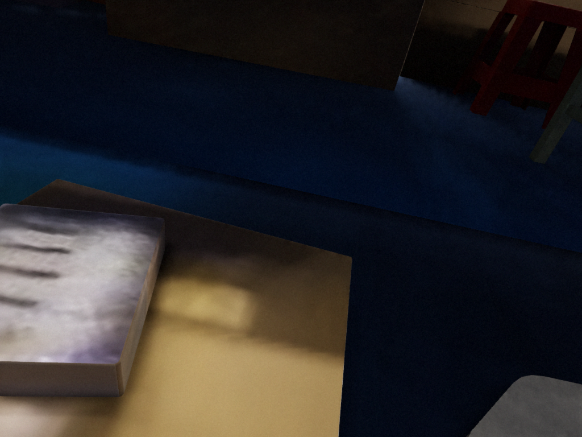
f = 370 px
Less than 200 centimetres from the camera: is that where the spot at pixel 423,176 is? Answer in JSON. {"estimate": true}
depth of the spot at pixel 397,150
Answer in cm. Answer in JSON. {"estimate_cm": 111.2}
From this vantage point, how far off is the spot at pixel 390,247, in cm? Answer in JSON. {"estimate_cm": 68.5}
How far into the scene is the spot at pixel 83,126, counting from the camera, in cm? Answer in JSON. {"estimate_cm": 85.9}
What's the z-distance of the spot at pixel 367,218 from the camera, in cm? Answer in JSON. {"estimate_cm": 75.5}
